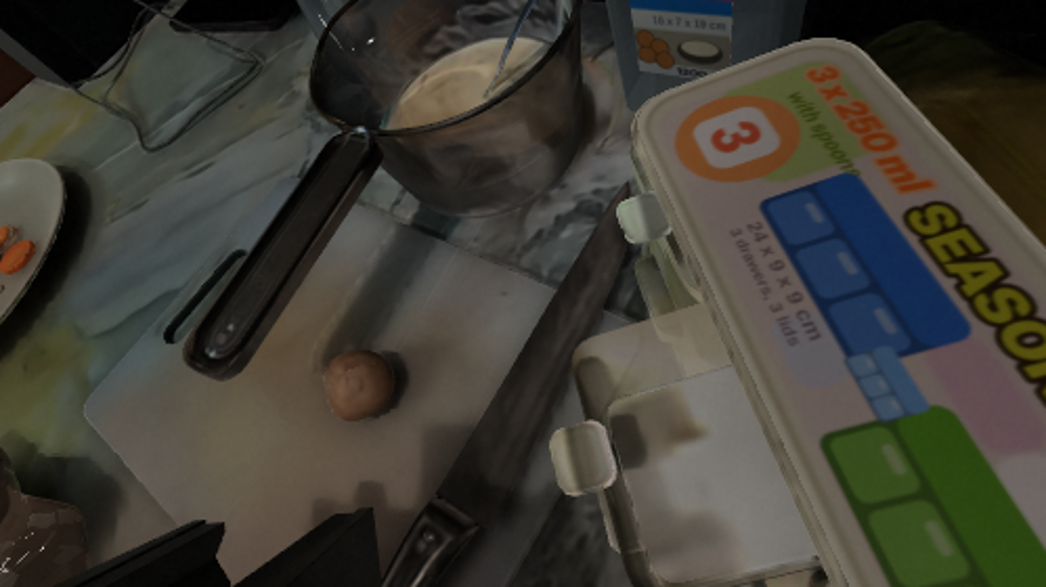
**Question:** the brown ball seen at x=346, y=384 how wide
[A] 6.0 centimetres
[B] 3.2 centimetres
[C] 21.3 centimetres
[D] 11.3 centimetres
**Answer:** [B]

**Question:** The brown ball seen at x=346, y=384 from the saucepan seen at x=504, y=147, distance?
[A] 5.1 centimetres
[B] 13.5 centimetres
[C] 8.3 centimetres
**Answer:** [B]

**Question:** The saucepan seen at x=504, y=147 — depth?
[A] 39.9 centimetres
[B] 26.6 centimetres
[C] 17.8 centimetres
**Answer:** [B]

